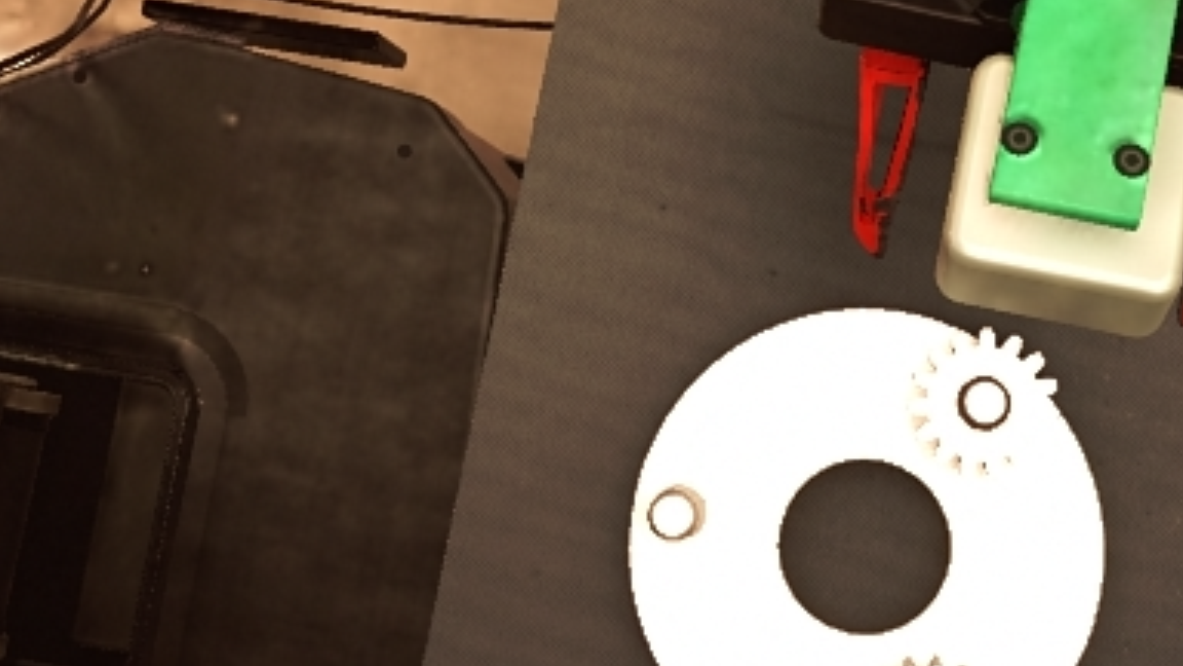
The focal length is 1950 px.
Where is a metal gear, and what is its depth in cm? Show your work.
Position in the image: (1015, 368)
Opposite edges: (927, 397), (1059, 410)
Span in the image = sqrt((1059 - 927)^2 + (410 - 397)^2) = 133 px
Real span: about 3.7 cm
Distance = focal length * real span / span in the image = 1950 * 3.7 / 133 = 54.2 cm
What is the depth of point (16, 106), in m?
1.202
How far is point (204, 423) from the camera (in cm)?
118.1
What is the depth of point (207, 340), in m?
1.185
